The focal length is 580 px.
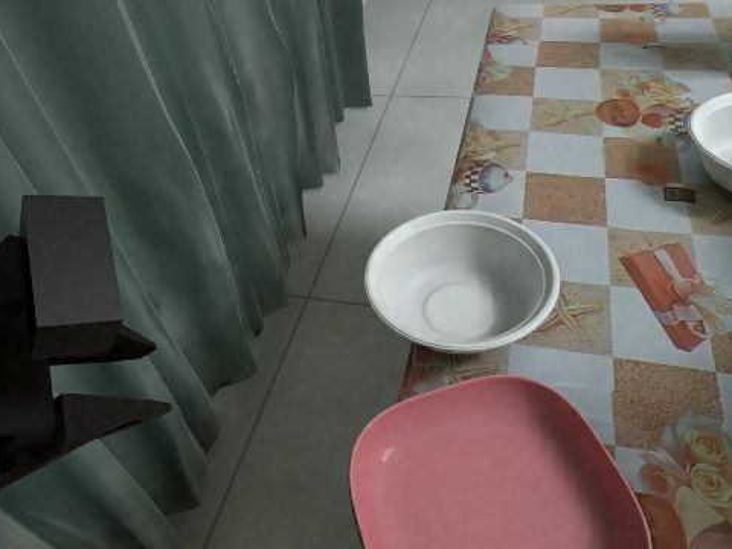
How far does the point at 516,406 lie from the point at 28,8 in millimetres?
580

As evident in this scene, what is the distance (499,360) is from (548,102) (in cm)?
34.9

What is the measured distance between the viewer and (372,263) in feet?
1.42

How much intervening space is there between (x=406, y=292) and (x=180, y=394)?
52.3cm

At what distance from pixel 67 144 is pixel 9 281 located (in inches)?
22.54

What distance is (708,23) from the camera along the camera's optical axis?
722 mm

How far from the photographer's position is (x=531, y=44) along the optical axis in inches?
28.88

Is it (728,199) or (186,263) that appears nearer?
(728,199)

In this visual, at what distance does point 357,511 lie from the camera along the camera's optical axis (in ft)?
1.04

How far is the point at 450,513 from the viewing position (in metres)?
0.34

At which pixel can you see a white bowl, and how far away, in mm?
[513,288], 453 mm

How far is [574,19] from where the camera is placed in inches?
30.27

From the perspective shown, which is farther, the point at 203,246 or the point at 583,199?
the point at 203,246

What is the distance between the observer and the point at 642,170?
0.55 metres

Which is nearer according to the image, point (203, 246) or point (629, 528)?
point (629, 528)

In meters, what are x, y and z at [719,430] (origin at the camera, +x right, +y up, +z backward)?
(0.219, -0.097, -0.367)

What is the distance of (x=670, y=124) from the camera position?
1.931ft

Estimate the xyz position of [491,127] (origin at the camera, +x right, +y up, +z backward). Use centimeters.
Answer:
(13.3, 15.6, -61.9)
